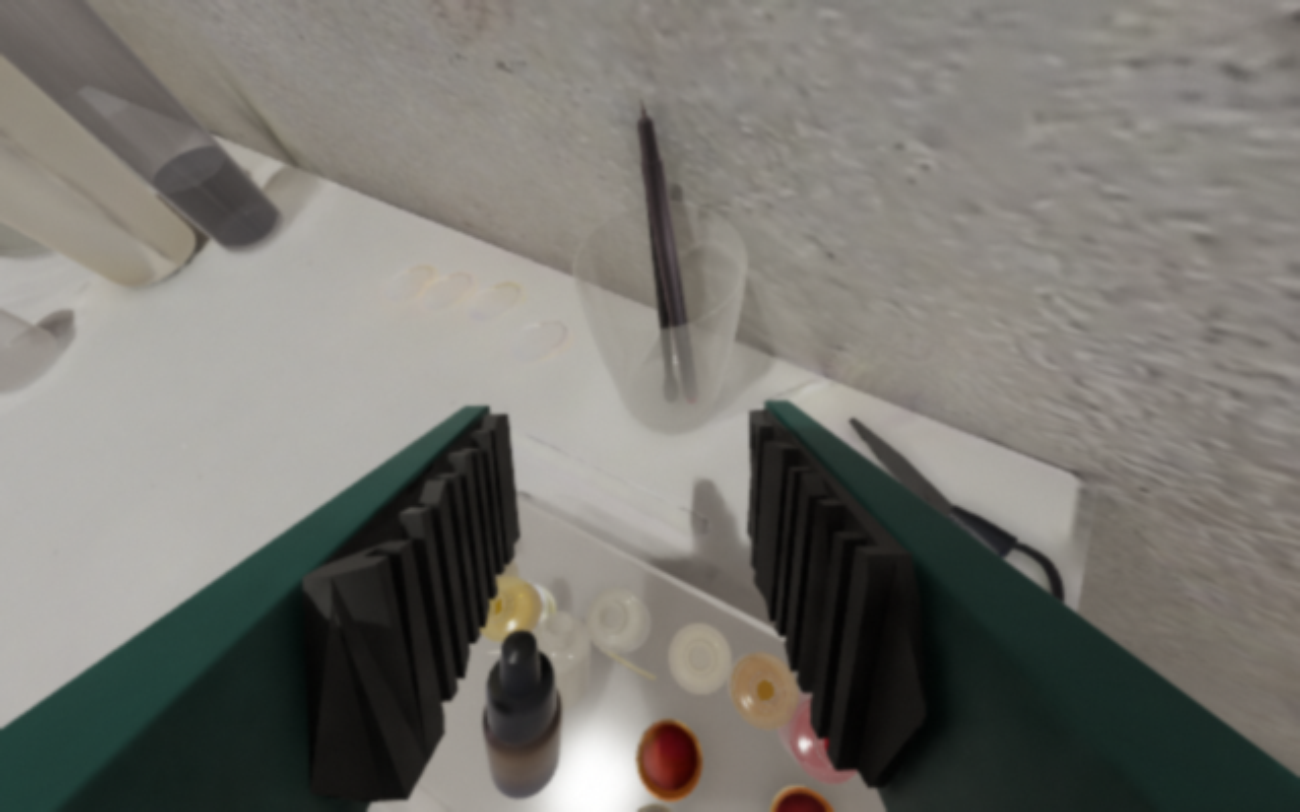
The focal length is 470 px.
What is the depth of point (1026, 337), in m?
0.18
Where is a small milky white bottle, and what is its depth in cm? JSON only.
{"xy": [699, 664], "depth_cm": 20.8}
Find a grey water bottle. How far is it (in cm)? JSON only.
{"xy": [110, 82], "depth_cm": 27.7}
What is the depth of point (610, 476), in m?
0.26
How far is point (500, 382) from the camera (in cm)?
29.7
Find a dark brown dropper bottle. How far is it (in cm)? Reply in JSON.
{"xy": [508, 762], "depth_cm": 16.2}
